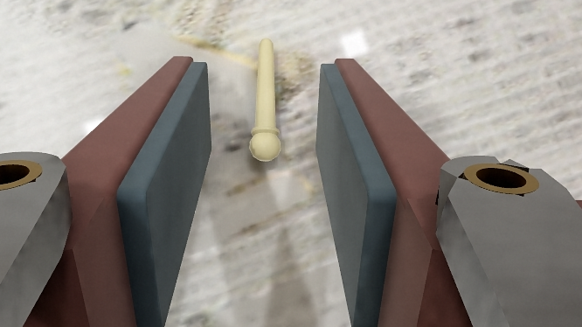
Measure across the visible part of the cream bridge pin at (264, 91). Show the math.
Real size ≈ 3.0 cm
Edges: (264, 38), (264, 161)
Apparent size = 161 - 38 = 123 px
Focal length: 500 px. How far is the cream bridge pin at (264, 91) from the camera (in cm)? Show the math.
Depth = focal length · real size / apparent size = 500 · 3.0 / 123 = 12.2 cm
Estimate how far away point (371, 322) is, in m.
0.061
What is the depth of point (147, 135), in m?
0.065
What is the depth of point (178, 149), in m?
0.071
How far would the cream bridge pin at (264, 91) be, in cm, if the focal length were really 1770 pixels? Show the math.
Depth = focal length · real size / apparent size = 1770 · 3.0 / 123 = 43.2 cm
